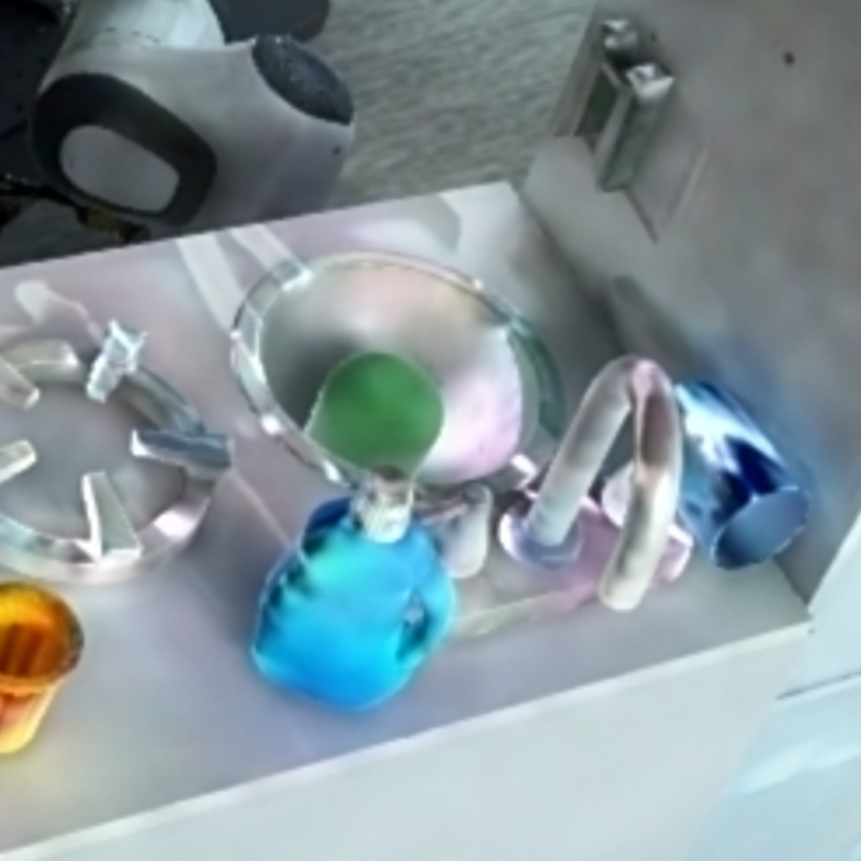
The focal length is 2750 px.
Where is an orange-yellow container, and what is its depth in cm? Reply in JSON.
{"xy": [8, 649], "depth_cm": 112.8}
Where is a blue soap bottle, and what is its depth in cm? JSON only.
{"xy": [365, 635], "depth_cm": 114.0}
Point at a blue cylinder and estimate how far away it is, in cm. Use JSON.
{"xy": [754, 523], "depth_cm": 129.7}
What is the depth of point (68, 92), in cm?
155.1
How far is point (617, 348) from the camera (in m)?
1.39
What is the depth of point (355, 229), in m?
1.41
